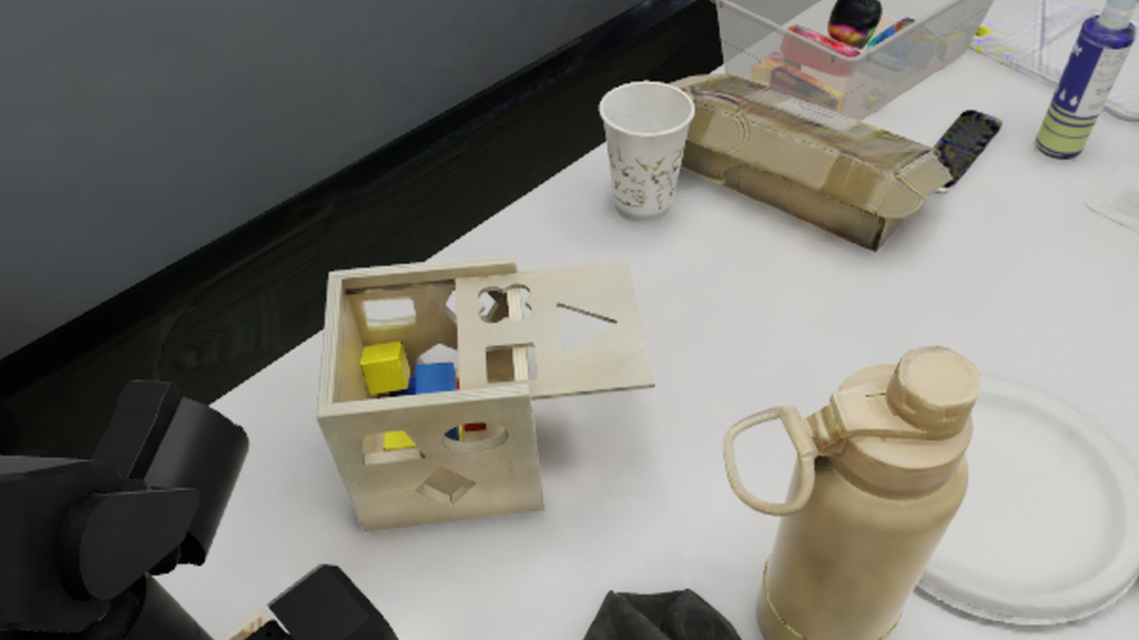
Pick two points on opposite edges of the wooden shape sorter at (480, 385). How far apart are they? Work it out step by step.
Actual span ≈ 22.3 cm
Endpoints: (317, 405), (650, 366)
Apparent span = sqrt((650 - 317)^2 + (405 - 366)^2) = 335 px
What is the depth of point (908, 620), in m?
0.64
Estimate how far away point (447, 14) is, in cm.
205.9
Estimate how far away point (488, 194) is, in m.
2.15
